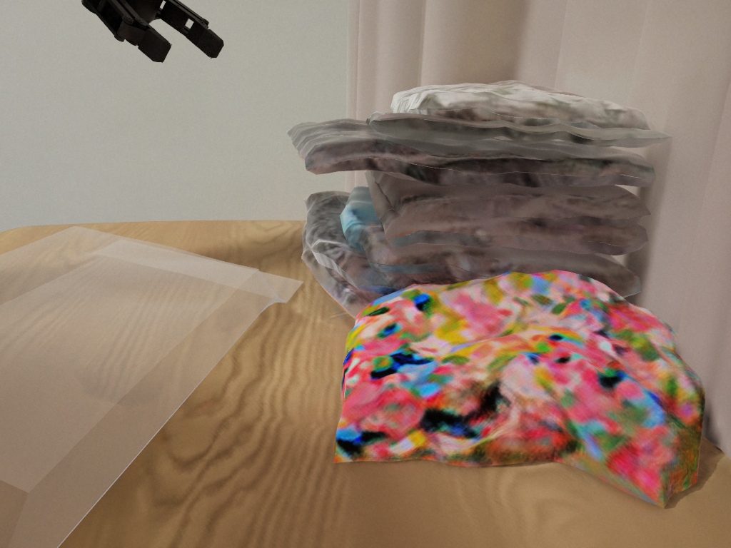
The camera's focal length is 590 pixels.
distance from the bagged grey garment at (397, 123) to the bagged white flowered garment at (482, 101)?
~61 mm
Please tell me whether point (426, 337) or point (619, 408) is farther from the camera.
point (426, 337)
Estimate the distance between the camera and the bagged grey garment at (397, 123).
~396 mm
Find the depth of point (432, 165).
~414 mm
